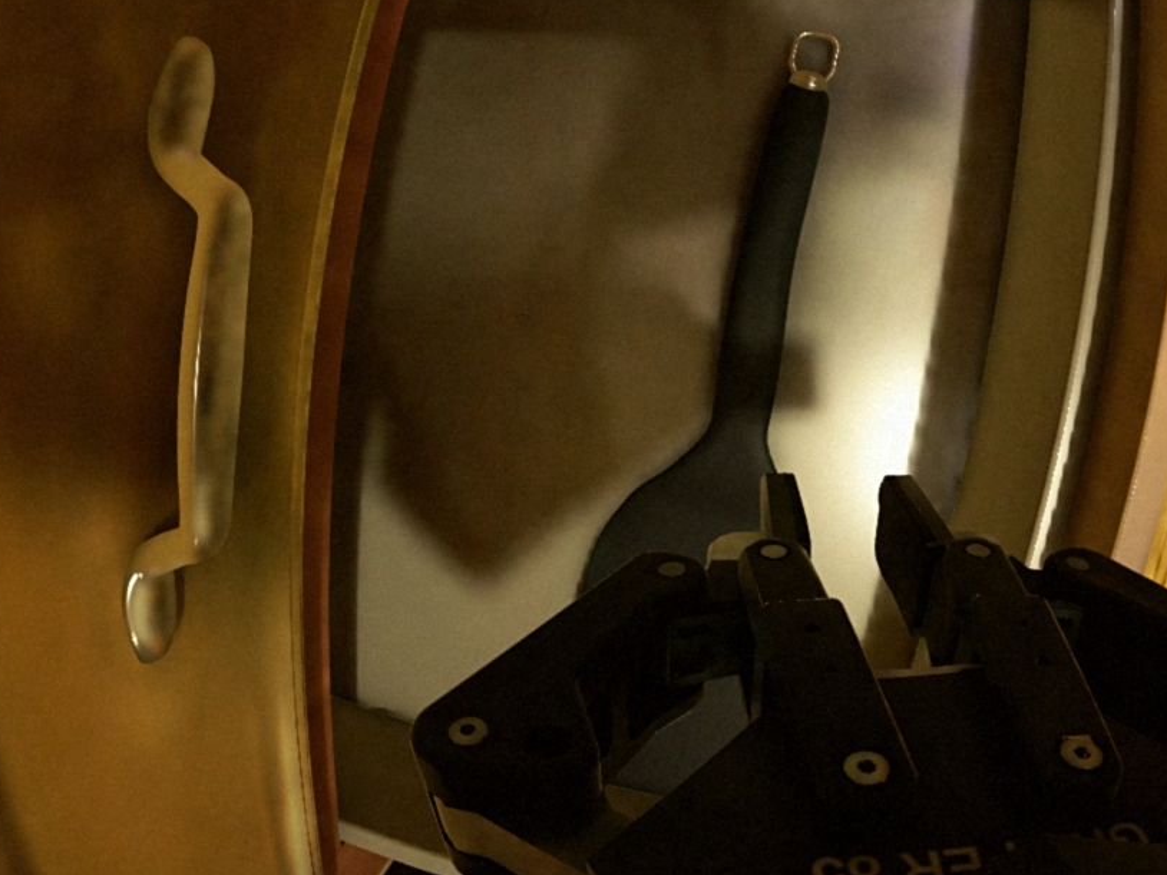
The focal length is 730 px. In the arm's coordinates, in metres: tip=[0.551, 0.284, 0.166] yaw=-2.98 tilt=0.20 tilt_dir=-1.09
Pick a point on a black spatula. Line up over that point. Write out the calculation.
Black spatula: pixel (664, 505)
Going straight down, the gripper lands at: (802, 431)
Error right in the picture ≈ -0.057 m
Error up in the picture ≈ -0.032 m
Picture right, in the arm's axes = (cos(yaw), sin(yaw)) = (cos(-2.98), sin(-2.98)) = (-0.987, -0.161)
Picture up, in the arm's axes = (-sin(yaw), cos(yaw)) = (0.161, -0.987)
Move = error right · picture right + error up · picture up = -0.057 · (-0.987, -0.161) + (-0.032) · (0.161, -0.987) = (0.051, 0.041) m
Goal = tip + move = (0.551, 0.284) + (0.051, 0.041) = (0.602, 0.325) m
Distance to move = √(0.051² + 0.041²) = 0.065 m
Lined up before the move (within 0.02 m)? 0.065 ≥ 0.02, so no
